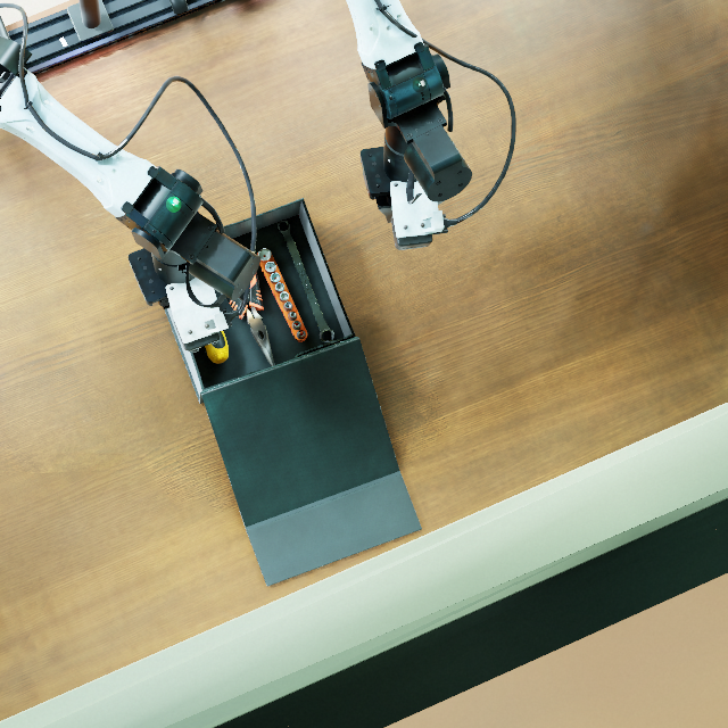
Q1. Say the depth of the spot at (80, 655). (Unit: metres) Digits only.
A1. 2.94

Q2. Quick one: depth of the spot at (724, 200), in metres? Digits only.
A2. 3.10

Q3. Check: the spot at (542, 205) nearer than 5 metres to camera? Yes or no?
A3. yes

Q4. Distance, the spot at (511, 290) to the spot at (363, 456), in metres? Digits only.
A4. 0.28

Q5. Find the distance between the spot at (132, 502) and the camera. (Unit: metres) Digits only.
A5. 2.97

